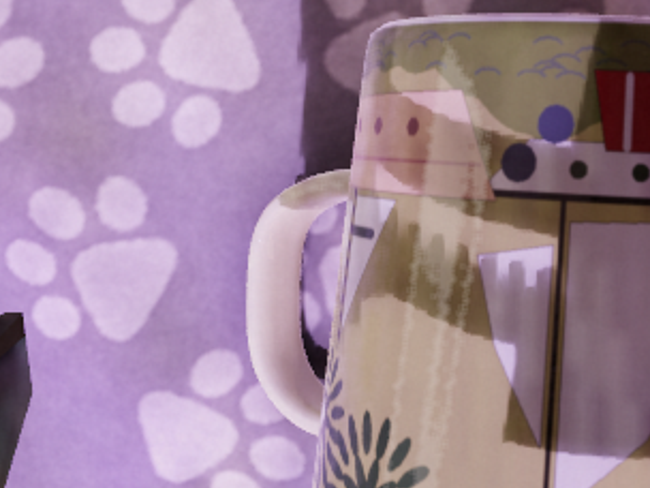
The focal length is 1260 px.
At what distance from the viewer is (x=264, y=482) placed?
27.1 cm

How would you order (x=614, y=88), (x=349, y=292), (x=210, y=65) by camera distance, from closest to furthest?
(x=614, y=88) < (x=349, y=292) < (x=210, y=65)

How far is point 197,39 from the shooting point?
260mm

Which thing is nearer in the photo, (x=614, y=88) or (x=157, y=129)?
(x=614, y=88)

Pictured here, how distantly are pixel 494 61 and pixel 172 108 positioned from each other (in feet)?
0.349

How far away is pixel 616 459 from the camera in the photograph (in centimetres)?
16.7

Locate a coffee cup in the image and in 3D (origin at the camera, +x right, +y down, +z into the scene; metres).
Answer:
[559,414], at (0.031, 0.023, 0.168)

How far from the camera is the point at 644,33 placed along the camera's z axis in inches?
6.55

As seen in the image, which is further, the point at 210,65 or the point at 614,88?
the point at 210,65

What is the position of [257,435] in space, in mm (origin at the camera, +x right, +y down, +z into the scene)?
(-14, 40, 270)

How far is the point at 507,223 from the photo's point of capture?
171 millimetres

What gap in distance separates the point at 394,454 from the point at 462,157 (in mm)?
44

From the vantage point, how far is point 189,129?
263 millimetres

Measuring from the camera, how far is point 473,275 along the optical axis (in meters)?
0.173

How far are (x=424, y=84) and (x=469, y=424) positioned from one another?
49mm

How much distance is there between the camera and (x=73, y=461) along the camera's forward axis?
278 millimetres

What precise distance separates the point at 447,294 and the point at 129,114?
113 millimetres

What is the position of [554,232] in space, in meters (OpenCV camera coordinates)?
(0.031, -0.002, 0.168)
